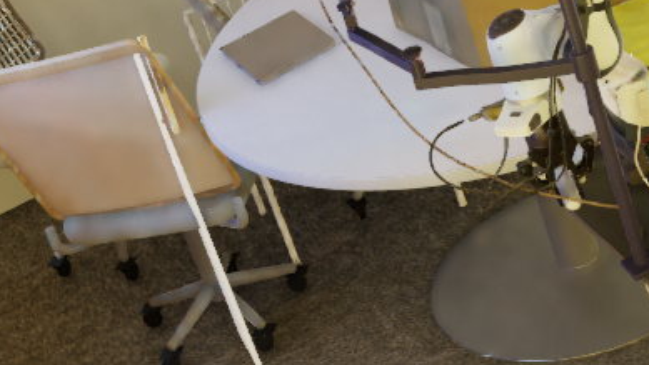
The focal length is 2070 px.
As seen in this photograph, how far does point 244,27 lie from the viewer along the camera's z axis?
4.77 metres

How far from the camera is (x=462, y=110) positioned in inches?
161.88

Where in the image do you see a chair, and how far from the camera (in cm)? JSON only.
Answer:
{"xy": [75, 169], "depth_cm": 465.0}

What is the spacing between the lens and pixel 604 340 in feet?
14.92

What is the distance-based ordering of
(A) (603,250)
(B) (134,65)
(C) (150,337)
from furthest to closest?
(C) (150,337) > (A) (603,250) > (B) (134,65)

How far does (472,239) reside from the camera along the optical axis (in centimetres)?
506.0

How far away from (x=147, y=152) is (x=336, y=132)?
0.56 metres

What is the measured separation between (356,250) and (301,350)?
401 millimetres

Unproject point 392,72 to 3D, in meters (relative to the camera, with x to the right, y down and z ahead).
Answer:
(0.143, -0.231, 4.347)

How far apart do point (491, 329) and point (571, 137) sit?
4.260ft

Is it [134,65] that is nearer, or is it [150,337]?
[134,65]

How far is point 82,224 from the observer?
4777 mm

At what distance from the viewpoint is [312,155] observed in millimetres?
4149

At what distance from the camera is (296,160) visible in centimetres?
415.3

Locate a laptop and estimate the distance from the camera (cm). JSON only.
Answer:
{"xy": [249, 54], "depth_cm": 460.4}

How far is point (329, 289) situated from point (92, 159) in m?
0.78

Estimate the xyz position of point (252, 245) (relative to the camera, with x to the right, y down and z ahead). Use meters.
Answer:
(-0.187, 0.165, 5.382)

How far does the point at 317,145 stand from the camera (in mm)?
4178
